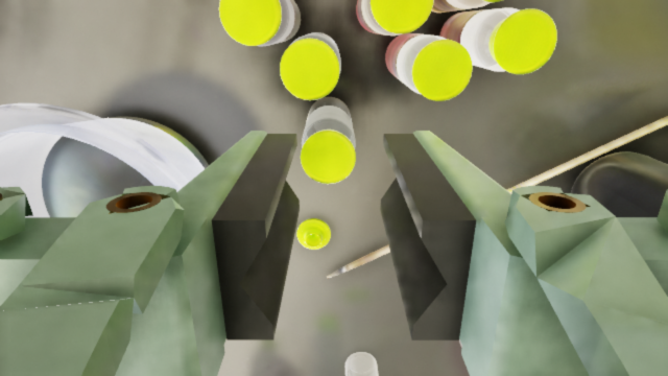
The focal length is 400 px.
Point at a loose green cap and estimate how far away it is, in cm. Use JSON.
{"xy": [314, 236], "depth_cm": 19.4}
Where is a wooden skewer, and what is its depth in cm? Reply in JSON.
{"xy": [526, 183], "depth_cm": 18.3}
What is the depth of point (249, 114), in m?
0.175
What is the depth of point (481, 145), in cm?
18.0
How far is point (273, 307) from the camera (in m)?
0.066
